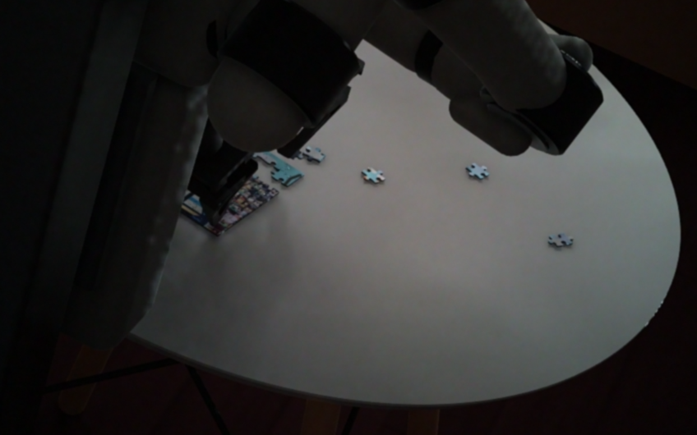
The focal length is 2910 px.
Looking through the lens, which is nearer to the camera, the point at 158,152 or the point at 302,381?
the point at 158,152

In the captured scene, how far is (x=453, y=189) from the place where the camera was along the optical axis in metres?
2.889

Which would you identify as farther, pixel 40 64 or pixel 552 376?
pixel 552 376

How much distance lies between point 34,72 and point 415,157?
32.58 inches

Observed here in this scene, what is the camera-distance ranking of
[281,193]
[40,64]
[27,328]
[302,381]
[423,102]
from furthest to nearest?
[423,102], [281,193], [302,381], [27,328], [40,64]

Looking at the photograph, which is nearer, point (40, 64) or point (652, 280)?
point (40, 64)

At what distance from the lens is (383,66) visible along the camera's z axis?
9.925 feet

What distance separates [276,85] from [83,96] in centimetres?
15.0

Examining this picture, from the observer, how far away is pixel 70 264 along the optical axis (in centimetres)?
232.6

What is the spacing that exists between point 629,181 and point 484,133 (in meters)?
0.561

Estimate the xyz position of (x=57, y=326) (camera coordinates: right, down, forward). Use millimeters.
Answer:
(-237, 89, 2377)

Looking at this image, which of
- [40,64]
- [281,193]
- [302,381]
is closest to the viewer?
[40,64]

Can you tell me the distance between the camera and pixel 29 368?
7.732 ft

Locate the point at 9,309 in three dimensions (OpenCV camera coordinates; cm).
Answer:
(-26.4, 7.2, 227.1)

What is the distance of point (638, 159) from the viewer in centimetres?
301.5

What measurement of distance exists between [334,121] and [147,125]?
0.644m

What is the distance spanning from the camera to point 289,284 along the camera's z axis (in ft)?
8.874

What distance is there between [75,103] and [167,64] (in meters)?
0.145

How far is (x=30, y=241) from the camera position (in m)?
2.227

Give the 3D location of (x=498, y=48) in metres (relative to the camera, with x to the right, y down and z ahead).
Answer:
(0.120, -0.135, 2.332)

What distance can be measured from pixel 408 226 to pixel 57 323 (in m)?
0.544

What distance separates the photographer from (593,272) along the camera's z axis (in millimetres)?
2843

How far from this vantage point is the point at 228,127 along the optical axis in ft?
7.270
